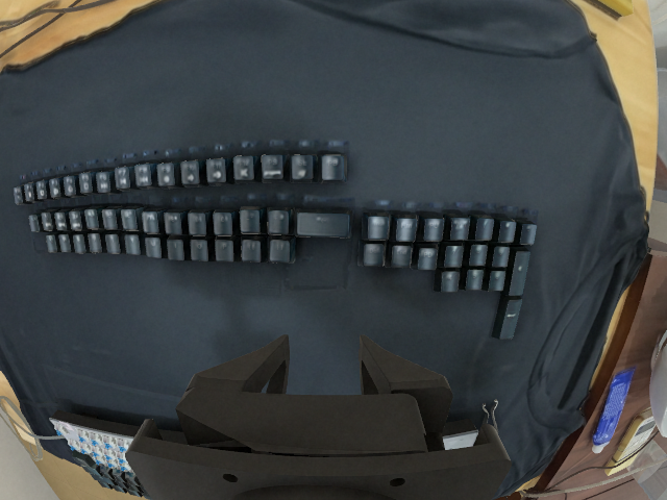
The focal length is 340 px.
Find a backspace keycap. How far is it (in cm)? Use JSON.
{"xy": [337, 222], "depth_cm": 20.4}
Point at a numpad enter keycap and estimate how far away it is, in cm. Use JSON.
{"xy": [512, 309], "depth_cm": 22.4}
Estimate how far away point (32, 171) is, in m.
0.200
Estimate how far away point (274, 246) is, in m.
0.210
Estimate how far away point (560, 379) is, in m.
0.257
